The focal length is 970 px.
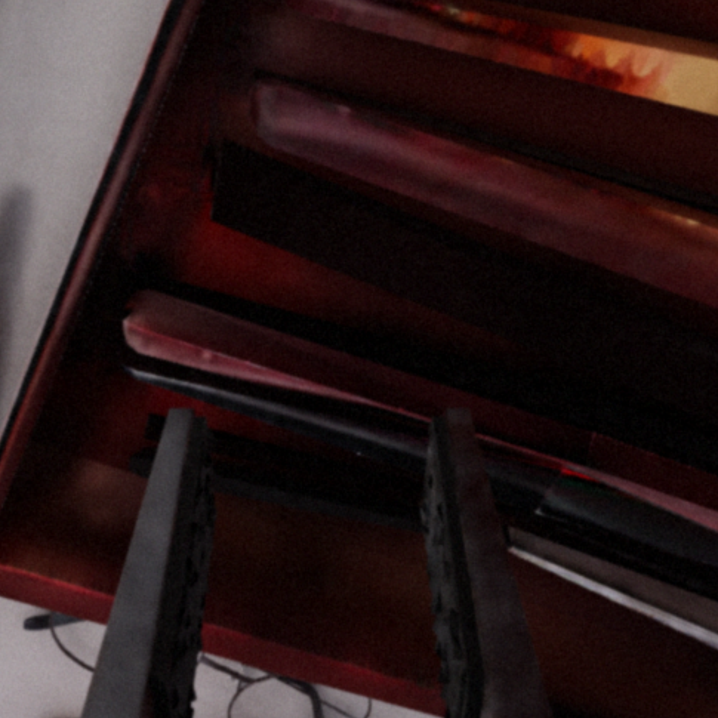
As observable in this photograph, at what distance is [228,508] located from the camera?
0.972 feet

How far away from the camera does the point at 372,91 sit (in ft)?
0.804

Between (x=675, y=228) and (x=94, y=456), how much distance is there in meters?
0.172

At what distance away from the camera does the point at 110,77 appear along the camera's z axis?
0.247 m

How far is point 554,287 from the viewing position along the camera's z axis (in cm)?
26.2

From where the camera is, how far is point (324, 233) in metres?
0.250

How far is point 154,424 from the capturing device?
10.93 inches

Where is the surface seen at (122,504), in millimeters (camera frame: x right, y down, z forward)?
(-70, 43, 282)

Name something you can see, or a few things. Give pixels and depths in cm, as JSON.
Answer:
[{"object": "thin white slab", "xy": [687, 618], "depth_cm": 32.3}]

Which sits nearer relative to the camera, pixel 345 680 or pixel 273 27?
pixel 273 27

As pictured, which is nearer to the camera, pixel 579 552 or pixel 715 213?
pixel 715 213

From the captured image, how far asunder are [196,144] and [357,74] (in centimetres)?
4.4

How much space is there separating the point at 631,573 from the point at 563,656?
0.120 ft

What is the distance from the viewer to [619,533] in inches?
12.13

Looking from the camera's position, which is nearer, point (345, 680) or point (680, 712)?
point (345, 680)

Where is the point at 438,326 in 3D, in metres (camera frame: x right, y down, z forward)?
(0.023, -0.009, 0.280)

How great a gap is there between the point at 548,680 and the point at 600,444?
8.8cm

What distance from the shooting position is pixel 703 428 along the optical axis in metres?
0.309
